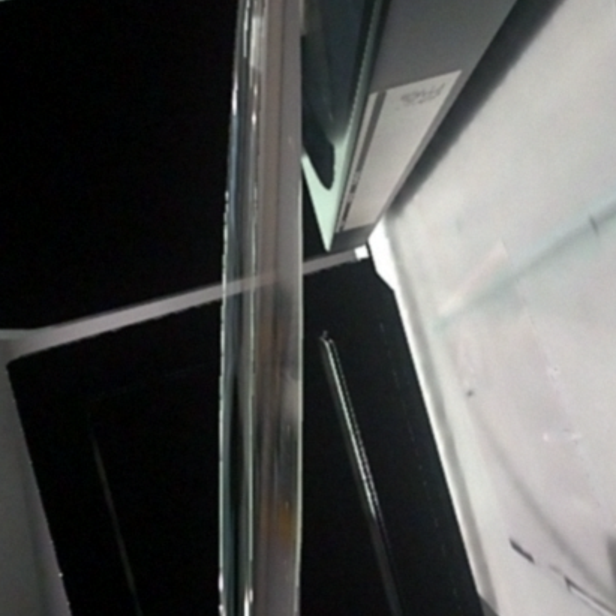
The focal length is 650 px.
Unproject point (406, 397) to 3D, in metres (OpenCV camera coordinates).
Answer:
(0.076, 0.068, 0.514)

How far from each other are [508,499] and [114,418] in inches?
12.11

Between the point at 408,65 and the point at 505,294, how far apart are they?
157mm

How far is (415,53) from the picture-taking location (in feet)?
0.50

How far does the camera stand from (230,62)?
514 millimetres

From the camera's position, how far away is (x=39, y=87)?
0.51m

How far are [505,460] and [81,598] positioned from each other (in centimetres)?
35.1

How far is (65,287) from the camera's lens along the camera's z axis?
50.5 centimetres

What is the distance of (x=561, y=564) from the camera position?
0.33 metres

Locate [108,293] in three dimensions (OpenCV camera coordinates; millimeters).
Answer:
(-158, -12, 505)

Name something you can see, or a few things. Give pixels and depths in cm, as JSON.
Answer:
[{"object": "glass plate", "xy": [245, 586], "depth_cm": 10.4}]

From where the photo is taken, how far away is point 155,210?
508 mm

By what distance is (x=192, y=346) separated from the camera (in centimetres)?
50.8

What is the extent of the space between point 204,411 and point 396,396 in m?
0.15

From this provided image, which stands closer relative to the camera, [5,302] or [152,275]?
[5,302]

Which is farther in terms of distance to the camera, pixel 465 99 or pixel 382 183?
pixel 382 183

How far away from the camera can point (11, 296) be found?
47.1 centimetres
